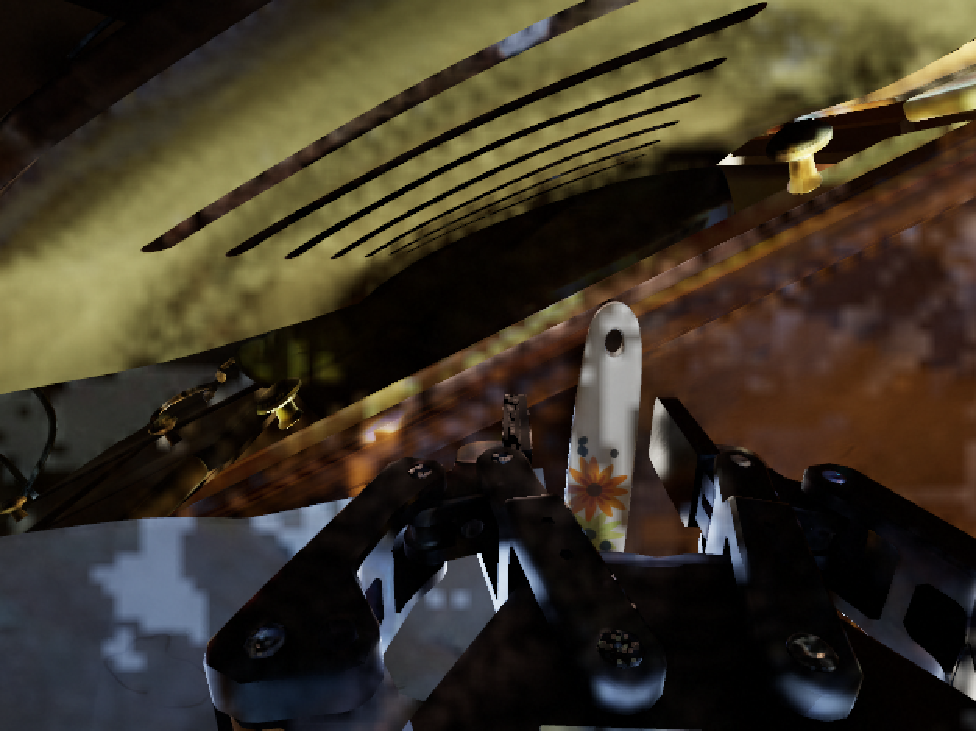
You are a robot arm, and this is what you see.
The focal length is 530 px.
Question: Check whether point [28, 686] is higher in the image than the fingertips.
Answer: no

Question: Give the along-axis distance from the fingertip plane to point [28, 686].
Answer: about 10 mm

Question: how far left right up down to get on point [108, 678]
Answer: left: 187 mm / down: 117 mm

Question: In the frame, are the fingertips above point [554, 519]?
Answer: yes

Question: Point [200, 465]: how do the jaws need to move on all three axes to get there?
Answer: left: 244 mm / down: 124 mm / forward: 186 mm

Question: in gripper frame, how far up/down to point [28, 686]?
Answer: down: 122 mm

